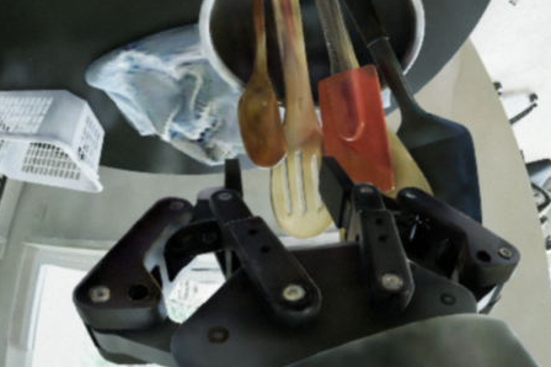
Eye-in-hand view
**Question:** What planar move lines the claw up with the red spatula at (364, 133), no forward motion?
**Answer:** It needs 2.6 in to the right and 0.3 in up.

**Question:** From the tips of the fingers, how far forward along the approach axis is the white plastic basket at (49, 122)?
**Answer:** 11.9 in ahead.

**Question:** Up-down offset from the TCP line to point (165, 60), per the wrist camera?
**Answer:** Estimate: 1.4 in up.

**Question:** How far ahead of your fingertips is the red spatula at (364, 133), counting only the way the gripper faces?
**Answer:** The red spatula at (364, 133) is 1.7 in ahead.

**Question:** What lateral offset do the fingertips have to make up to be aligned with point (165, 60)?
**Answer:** It's 4.2 in to the left.

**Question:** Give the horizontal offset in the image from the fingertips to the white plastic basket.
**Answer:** Should be 12.5 in to the left.

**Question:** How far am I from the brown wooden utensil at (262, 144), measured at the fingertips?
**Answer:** My estimate: 2.6 in.

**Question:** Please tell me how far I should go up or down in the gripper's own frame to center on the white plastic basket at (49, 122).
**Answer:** The TCP, moving up or down in the gripper's frame to center on the white plastic basket at (49, 122), needs to go 2.1 in down.

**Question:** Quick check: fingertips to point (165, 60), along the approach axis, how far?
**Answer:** Around 10.6 in forward.

